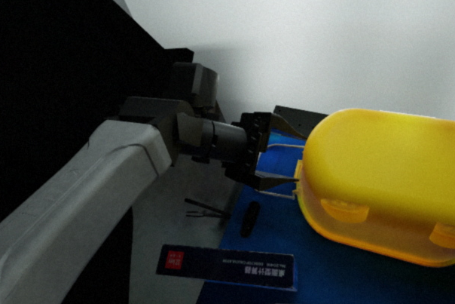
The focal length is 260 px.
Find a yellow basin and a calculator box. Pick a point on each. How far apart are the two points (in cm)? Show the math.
Yellow basin: at (360, 201), depth ~ 33.5 cm
Calculator box: at (175, 256), depth ~ 33.8 cm
Difference across the image ~ 24.9 cm
Depth difference = 33.8 - 33.5 = 0.3 cm
Distance = sqrt(difference across the image**2 + depth difference**2) = sqrt(24.9**2 + 0.3**2) = 24.9 cm
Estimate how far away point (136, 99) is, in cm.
29.1
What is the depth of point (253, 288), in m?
0.42
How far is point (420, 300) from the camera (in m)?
0.38
